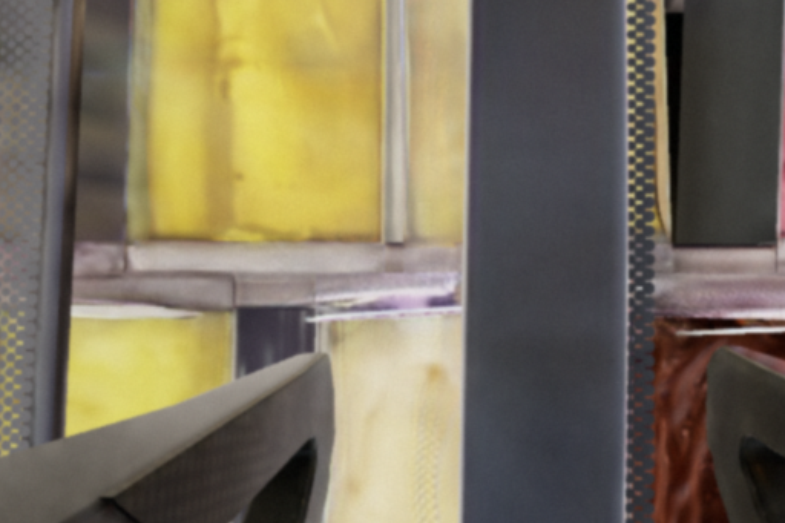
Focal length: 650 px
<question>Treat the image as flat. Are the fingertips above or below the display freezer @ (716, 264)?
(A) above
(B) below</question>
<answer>(B)</answer>
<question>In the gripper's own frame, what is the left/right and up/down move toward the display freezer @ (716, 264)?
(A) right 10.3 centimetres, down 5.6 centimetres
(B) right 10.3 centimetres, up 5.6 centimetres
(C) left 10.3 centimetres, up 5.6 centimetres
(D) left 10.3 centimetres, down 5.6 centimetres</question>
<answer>(A)</answer>
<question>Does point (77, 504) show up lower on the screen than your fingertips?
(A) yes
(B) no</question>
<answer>(A)</answer>
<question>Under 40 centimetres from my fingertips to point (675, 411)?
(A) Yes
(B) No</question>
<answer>(A)</answer>
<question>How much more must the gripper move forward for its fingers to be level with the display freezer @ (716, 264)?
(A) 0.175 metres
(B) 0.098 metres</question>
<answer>(A)</answer>
